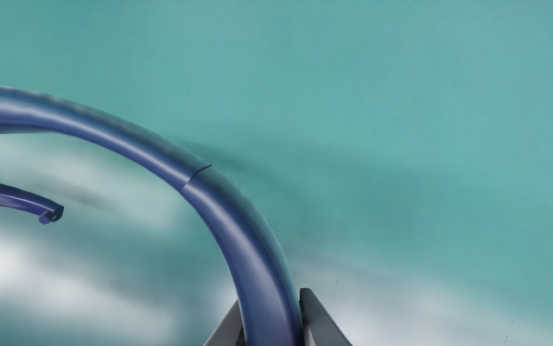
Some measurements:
Operator: Checking: how far is pixel (96,320) from my camera right now (meters)? Return JSON.
Robot: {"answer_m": 0.171}
Operator: Looking at this photo, what's the depth of pixel (277,235) (meters)? Return JSON.
Robot: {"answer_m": 0.168}
Operator: Pixel (255,63) closer than pixel (282,299)? Return JSON.
Robot: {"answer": false}
Operator: If you stretched a string from pixel (483,155) straight to pixel (255,63), how long would it be (meters)? Return JSON.
Robot: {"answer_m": 0.116}
Operator: How do pixel (354,121) and pixel (66,104) compare, which is closer to the camera? Return JSON.
Robot: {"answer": "pixel (66,104)"}
Operator: I want to know how far pixel (66,104) is from pixel (96,320). Measure in meters. Return JSON.
Robot: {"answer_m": 0.127}
Operator: Can you tell how far pixel (483,155) is from the camera (meters)? Return JSON.
Robot: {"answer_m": 0.164}
Operator: how far between pixel (277,235) and pixel (354,121)
Measure in meters. Return JSON.
Robot: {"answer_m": 0.064}
